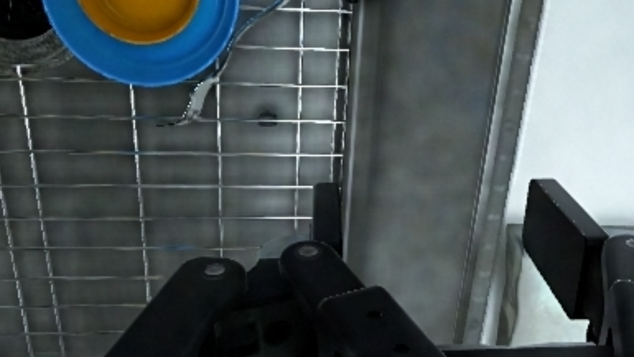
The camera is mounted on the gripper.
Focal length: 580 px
Which is nearest the camera out of pixel (506, 84) and the utensil seen at (198, 96)? pixel (506, 84)
So how far away from us is pixel (178, 176) in this picture? about 474 mm
Is pixel (633, 48) nearer to the point the photo was taken from than pixel (229, 124)? Write 1 for yes and 0 for no. 1
Tell me by how much pixel (79, 178) is farther from the camera than pixel (435, 257). about 166 mm
how far apart the utensil seen at (198, 96) and pixel (435, 257) about 213 mm
